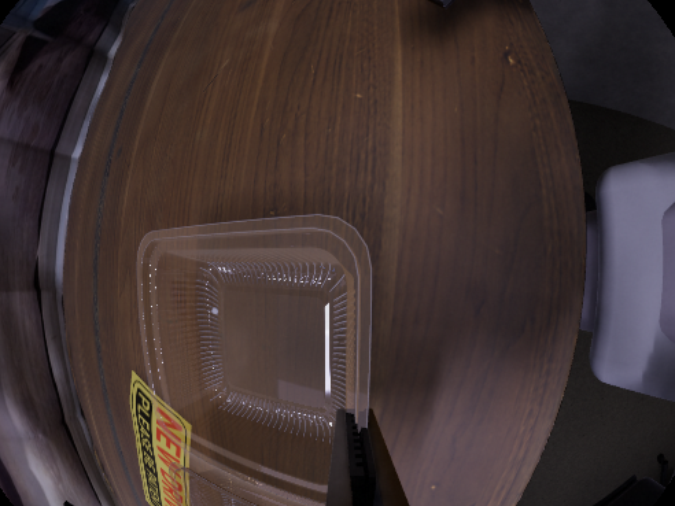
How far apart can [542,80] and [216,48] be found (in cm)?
28.5

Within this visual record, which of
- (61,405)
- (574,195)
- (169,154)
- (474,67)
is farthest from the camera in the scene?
(61,405)

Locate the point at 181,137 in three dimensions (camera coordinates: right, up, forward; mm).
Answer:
(-141, 105, 212)

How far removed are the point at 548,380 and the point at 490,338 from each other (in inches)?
1.83

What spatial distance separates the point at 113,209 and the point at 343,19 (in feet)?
1.019

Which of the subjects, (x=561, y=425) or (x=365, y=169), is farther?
(x=561, y=425)

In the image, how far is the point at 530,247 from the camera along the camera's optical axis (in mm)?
121

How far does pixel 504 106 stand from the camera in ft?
0.418

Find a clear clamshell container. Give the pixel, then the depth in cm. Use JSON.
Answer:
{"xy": [277, 335], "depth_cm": 14.5}

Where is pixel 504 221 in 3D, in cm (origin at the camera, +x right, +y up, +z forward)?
(8.7, 1.7, 12.7)

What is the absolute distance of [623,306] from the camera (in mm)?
220

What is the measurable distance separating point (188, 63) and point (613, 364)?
633mm

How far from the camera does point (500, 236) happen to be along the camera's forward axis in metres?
0.127

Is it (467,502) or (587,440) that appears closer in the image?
(467,502)

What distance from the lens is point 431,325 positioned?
0.449 ft

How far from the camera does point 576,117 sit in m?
0.762

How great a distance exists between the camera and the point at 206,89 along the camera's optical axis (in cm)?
20.7

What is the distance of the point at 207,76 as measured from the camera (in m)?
0.209
